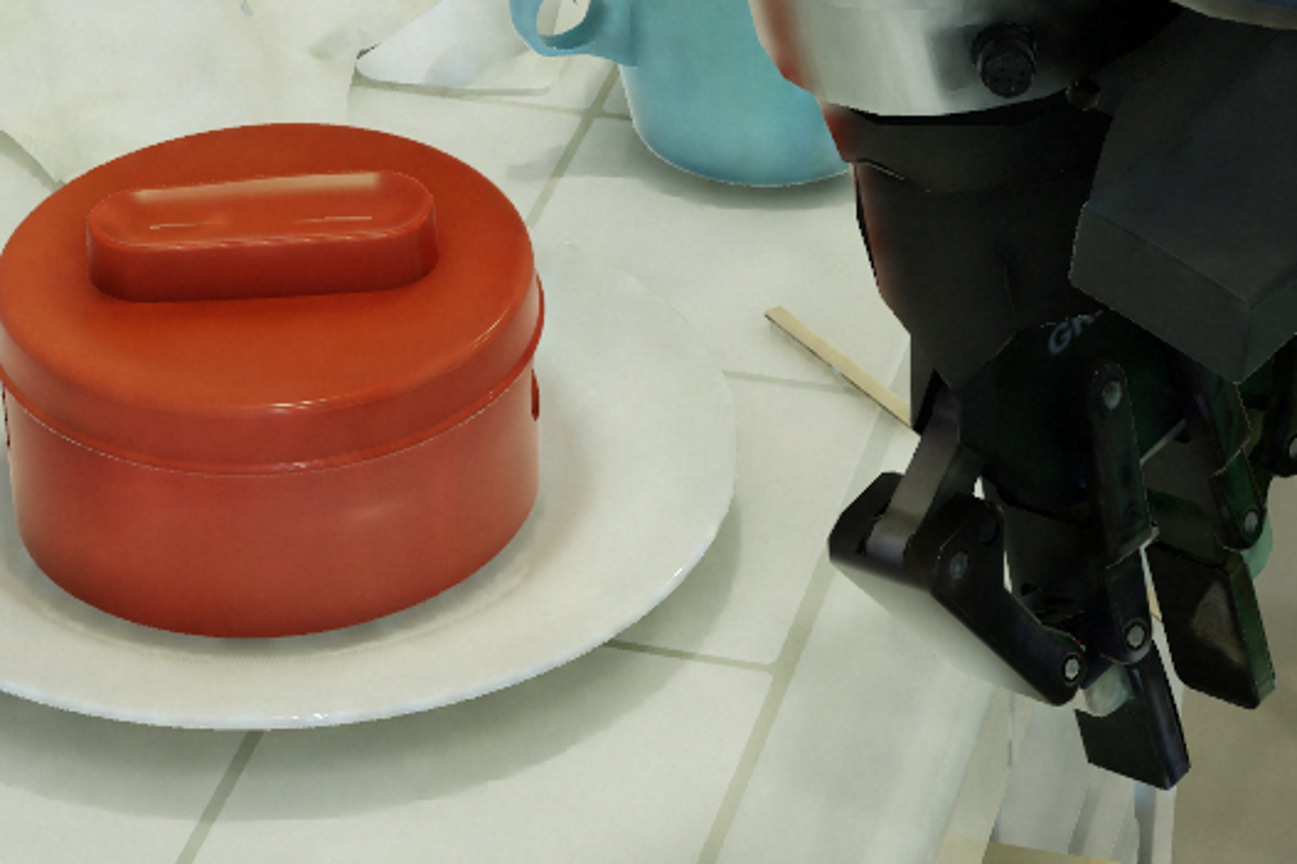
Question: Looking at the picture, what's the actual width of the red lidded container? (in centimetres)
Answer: 11.7 cm.

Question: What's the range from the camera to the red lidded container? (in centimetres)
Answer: 106.9 cm.

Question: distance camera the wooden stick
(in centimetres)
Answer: 116.7 cm.

